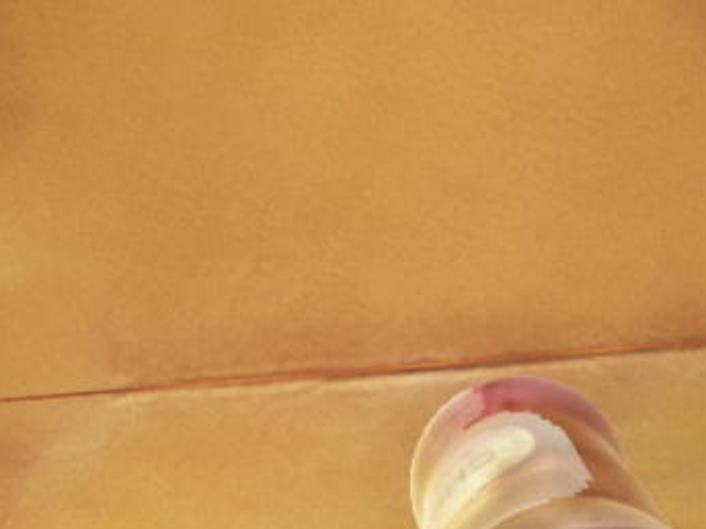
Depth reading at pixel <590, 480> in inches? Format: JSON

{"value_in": 7}

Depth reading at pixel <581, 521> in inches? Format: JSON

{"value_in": 6}

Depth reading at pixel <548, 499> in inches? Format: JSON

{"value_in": 7}

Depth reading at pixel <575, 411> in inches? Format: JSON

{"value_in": 9}

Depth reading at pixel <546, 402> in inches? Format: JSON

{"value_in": 9}

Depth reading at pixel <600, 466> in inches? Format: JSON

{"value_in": 7}

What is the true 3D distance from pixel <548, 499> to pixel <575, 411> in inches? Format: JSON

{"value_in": 2}

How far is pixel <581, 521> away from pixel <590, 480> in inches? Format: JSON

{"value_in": 1}

